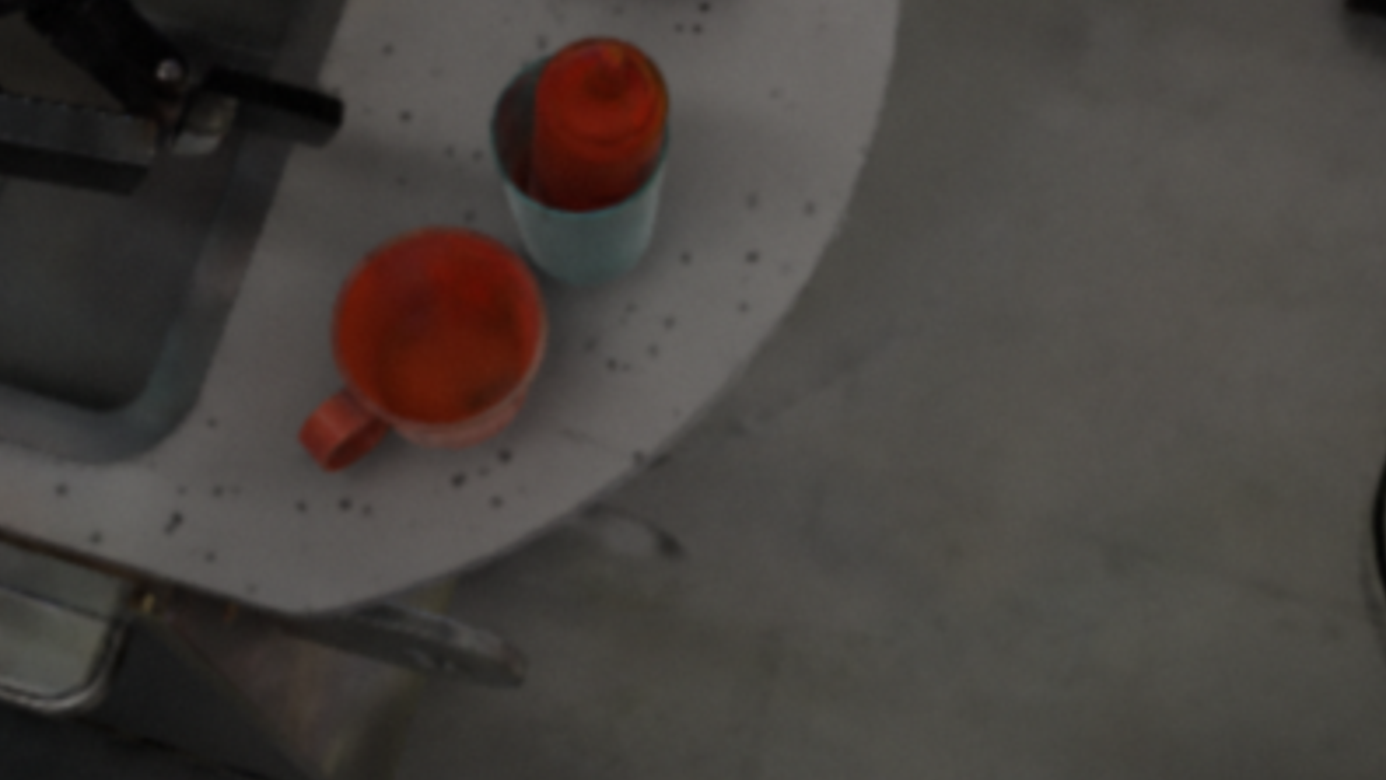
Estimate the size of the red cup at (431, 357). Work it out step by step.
Actual span ≈ 6.0 cm
Opposite edges: (409, 440), (466, 228)
Span in pixels = √((466 − 409)² + (440 − 228)²) = 220 px
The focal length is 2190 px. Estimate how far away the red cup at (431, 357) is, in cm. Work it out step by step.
Distance from the camera = focal length × actual span / span in pixels = 2190 × 6.0 / 220 = 59.7 cm
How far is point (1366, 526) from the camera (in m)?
1.158
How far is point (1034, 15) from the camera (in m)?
1.289
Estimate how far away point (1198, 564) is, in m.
1.152
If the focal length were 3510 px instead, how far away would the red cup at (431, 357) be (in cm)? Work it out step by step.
Distance from the camera = focal length × actual span / span in pixels = 3510 × 6.0 / 220 = 95.7 cm
